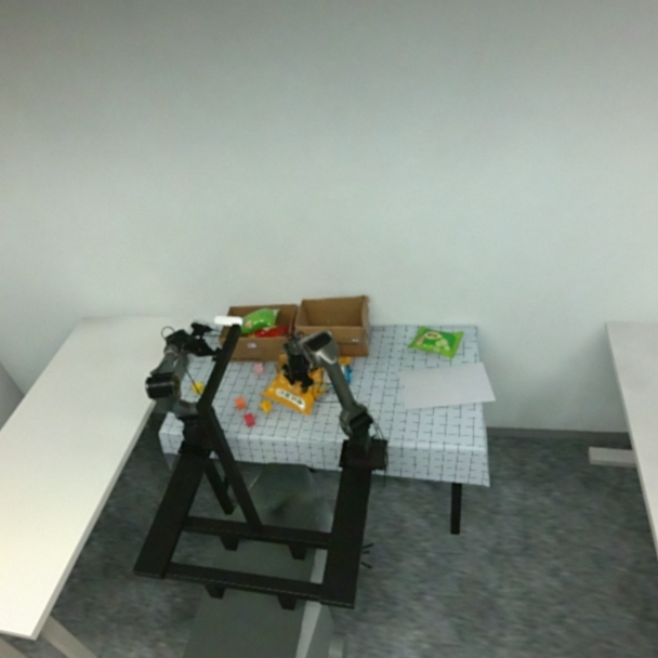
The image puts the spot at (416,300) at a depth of 2.38 m.
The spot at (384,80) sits 1.78 m from the camera.
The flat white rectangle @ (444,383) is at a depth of 2.20 m.
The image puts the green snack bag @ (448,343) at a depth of 2.28 m.
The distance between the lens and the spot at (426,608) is 2.34 m.
